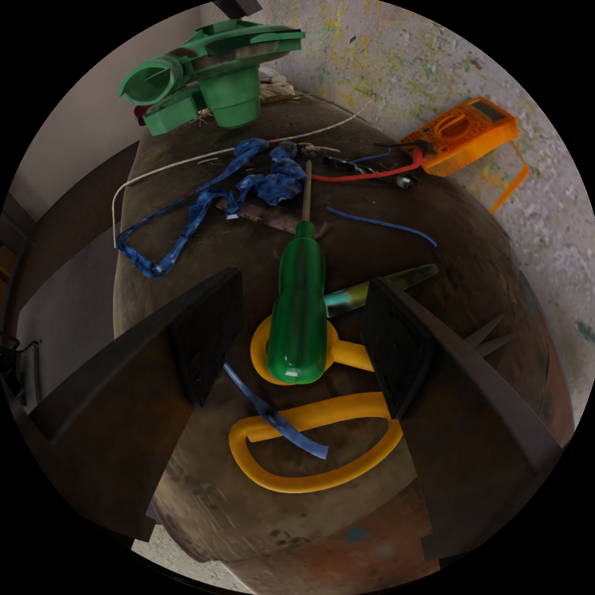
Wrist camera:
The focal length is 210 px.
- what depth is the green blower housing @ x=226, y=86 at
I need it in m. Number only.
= 0.127
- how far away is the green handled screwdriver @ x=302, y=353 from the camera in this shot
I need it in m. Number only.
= 0.067
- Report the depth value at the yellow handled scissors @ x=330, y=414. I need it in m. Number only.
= 0.077
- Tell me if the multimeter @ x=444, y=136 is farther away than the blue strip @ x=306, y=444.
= Yes
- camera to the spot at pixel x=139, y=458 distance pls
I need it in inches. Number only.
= 0.8
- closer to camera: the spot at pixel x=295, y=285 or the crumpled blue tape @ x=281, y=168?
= spot at pixel x=295, y=285
